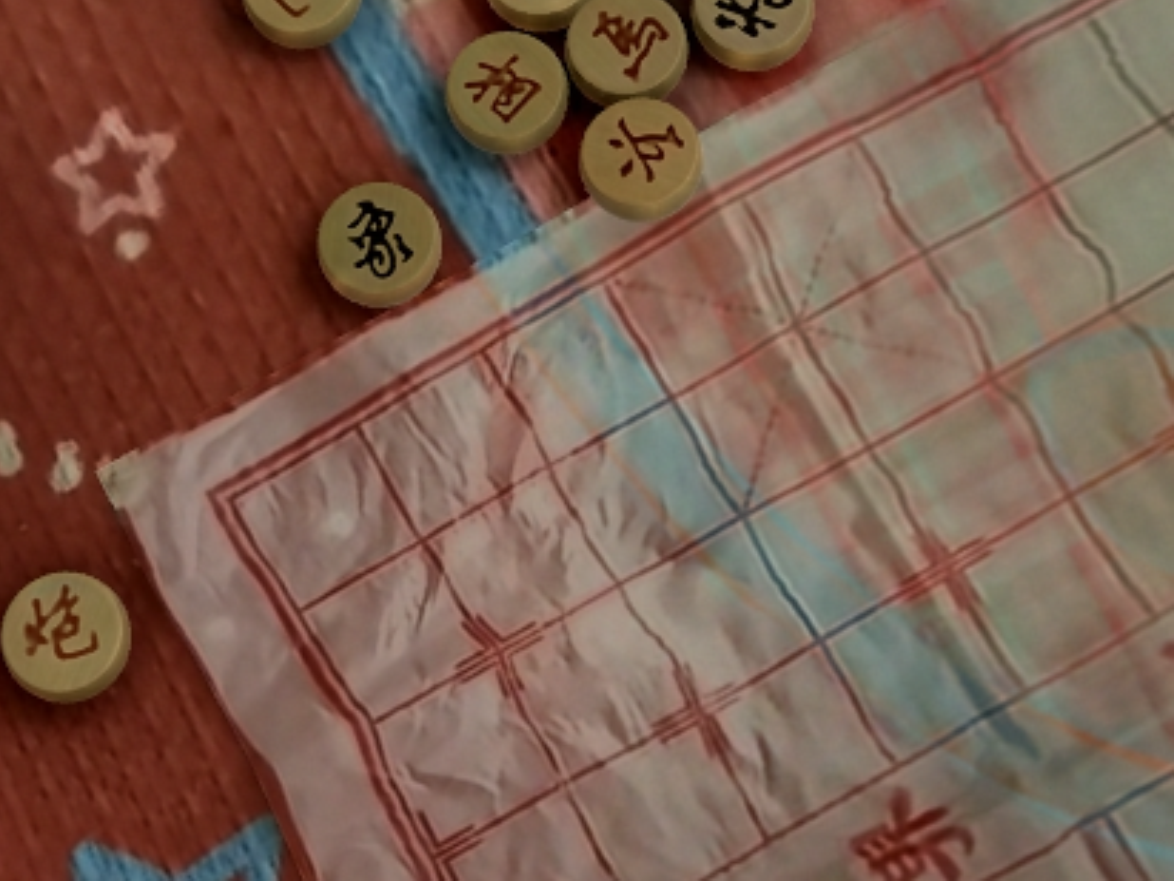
How wide is the red cannon located at (58, 611), for grasping purposes?
2.7 cm.
